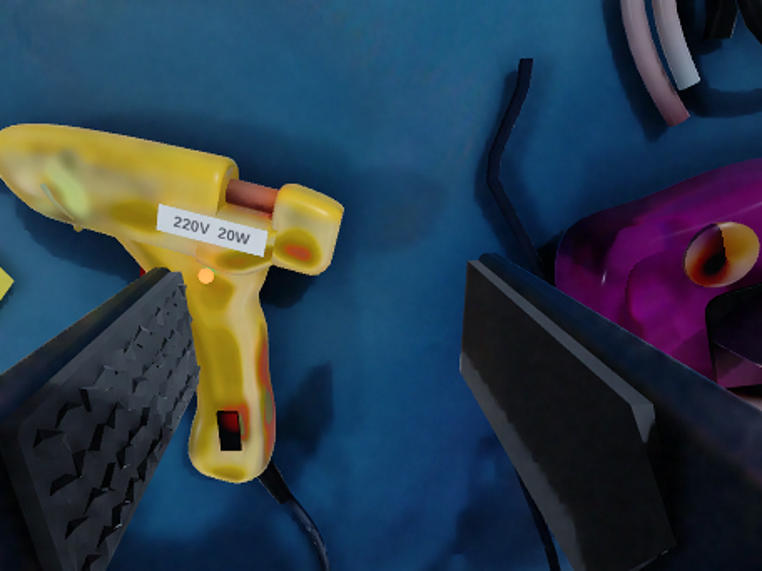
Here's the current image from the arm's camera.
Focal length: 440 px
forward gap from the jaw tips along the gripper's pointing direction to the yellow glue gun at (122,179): 4.4 cm.
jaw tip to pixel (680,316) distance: 9.3 cm.
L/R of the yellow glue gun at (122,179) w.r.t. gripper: Left.
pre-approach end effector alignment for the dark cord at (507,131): Right by 5.2 cm, then up by 3.7 cm.
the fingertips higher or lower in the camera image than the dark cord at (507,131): Lower.
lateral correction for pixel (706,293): Right by 9.4 cm.
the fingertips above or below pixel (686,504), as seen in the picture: Above.
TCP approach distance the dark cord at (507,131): 5.2 cm.
